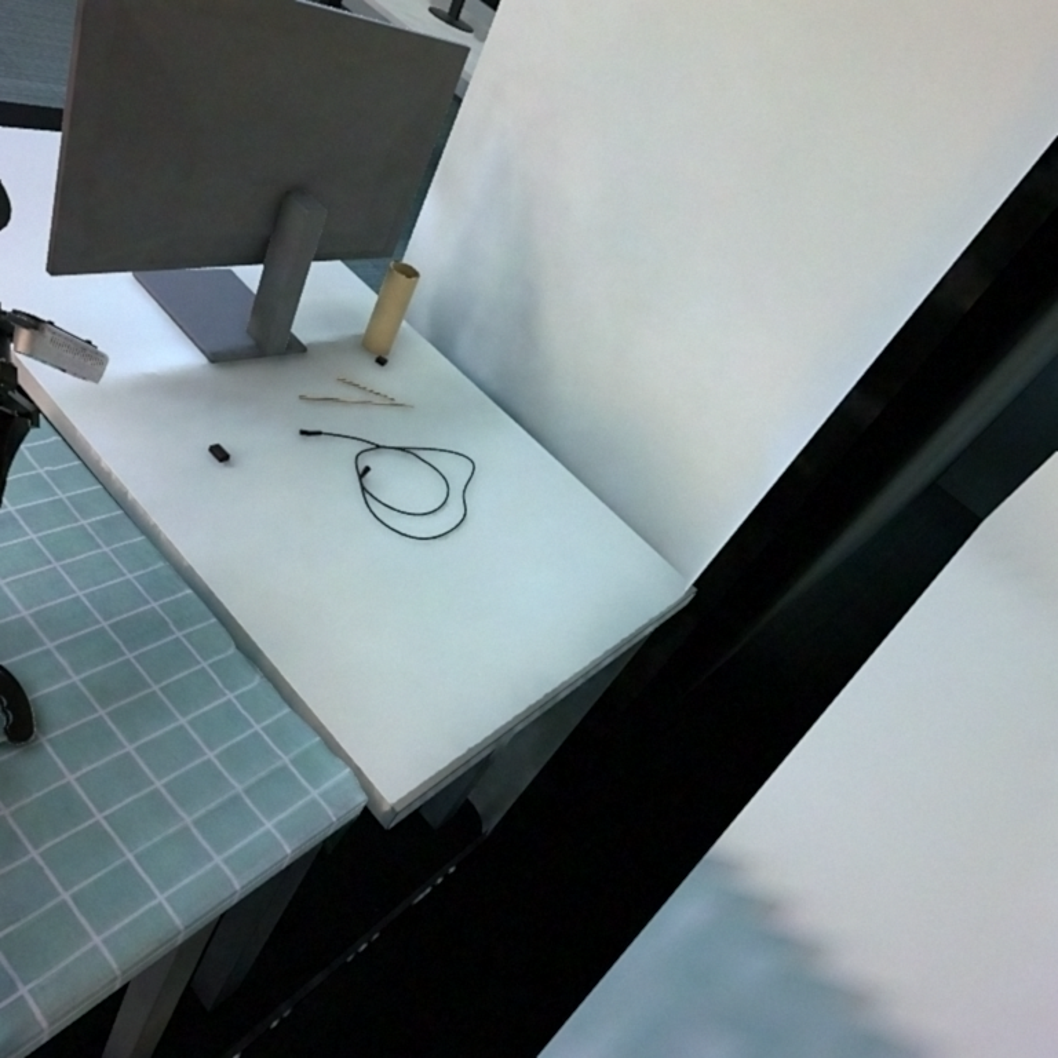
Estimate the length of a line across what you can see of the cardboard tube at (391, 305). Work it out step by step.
True size ≈ 14.2 cm
Edges: (373, 353), (407, 263)
Apparent size = sqrt((407 - 373)^2 + (353 - 263)^2) = 96 px
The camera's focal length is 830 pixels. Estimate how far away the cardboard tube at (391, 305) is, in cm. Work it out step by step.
Distance from the camera = focal length * true size / apparent size = 830 * 14.2 / 96 = 122.8 cm
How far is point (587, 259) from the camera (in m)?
1.19
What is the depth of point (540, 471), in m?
1.23
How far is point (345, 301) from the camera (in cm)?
134.3
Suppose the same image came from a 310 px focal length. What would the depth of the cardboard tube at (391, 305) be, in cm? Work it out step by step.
Distance from the camera = focal length * true size / apparent size = 310 * 14.2 / 96 = 45.9 cm
